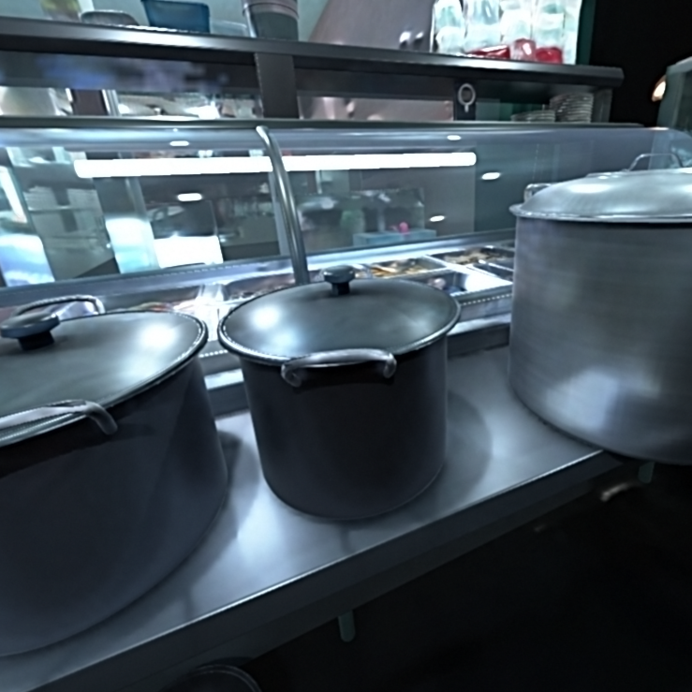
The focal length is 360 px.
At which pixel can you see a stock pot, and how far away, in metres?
[88,511], 0.323 metres

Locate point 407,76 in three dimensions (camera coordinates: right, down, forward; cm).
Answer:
(18.6, -74.7, 88.1)

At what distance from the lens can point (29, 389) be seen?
1.009 feet

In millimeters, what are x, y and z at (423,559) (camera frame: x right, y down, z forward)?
(227, 539, 973)

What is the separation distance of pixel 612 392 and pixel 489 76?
998 mm

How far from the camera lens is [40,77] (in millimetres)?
879

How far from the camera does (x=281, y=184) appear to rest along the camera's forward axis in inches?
24.47

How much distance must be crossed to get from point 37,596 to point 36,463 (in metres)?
0.115

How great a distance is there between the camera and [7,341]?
399 millimetres

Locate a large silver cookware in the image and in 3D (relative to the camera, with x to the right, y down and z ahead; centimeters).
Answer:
(622, 190), at (32.1, -17.9, 34.7)

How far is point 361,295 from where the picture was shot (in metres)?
0.411

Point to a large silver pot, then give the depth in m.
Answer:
(678, 344), 0.338 m

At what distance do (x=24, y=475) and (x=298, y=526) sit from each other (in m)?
0.237

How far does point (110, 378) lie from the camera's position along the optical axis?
31.9cm

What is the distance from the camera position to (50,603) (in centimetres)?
33.6

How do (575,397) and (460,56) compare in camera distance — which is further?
(460,56)

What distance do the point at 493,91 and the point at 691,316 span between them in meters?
1.115

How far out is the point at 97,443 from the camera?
0.312 metres

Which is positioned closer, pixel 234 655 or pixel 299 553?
pixel 299 553

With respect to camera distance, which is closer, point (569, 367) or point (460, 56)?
point (569, 367)
